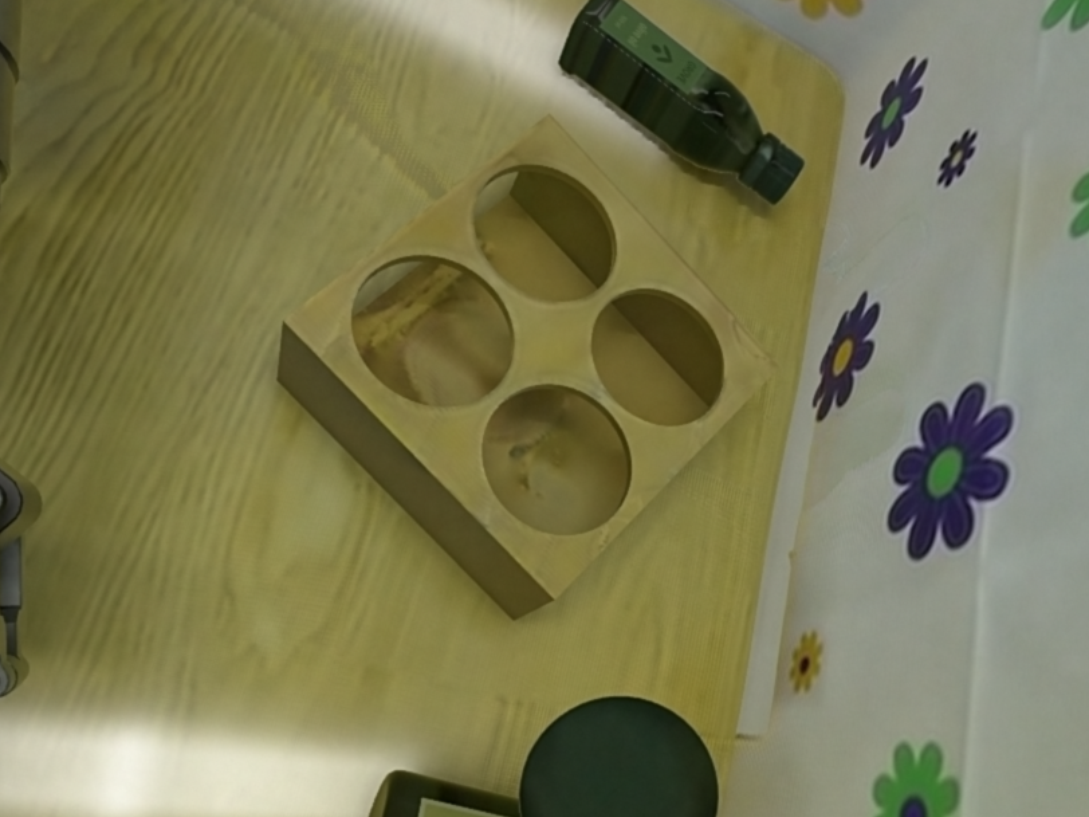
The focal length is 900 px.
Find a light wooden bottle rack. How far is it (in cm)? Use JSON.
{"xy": [562, 428], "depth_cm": 46.0}
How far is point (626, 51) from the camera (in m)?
0.487
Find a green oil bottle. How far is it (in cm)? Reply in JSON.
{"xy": [704, 113], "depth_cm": 49.6}
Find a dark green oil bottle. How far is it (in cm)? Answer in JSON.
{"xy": [622, 786], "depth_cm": 14.1}
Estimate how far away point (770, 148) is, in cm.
51.0
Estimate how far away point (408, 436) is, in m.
0.367
